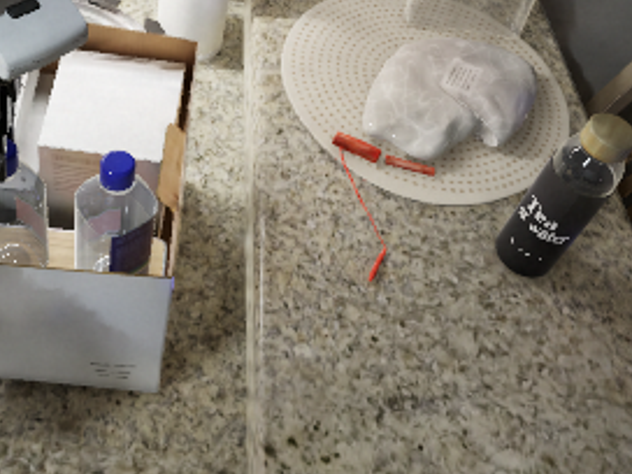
Input: Is the round placemat at pixel column 335, row 98 set back farther from the camera than the dark bottle at pixel column 565, row 173? Answer in JSON.
Output: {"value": true}
Input: Seen from the camera, which is farther off, pixel column 317, row 440 or pixel column 115, row 19? Answer in JSON.
Output: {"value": "pixel column 115, row 19"}
Input: If I'm looking through this camera, how far away is the white box at pixel column 115, row 324, in millimeters? Answer in JSON.
Output: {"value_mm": 777}
Input: depth from camera for pixel column 386, row 389
I need it in millimeters. Answer in JSON.
Output: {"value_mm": 867}
Input: Depth reading at pixel column 145, row 435, in millimeters? Answer in JSON.
Output: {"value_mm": 900}
Input: Which is closer to where the photo was taken from, pixel column 80, row 166 or pixel column 119, row 256? Answer in JSON.
Output: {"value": "pixel column 119, row 256"}
Input: i need the depth for pixel column 279, row 266
I need it in millimeters. Answer in JSON.
Output: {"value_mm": 920}
Input: how far is the round placemat at pixel column 335, row 98 from the white box at pixel column 115, row 324 in real life
I need it in millimeters. Answer in JSON.
Output: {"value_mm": 466}
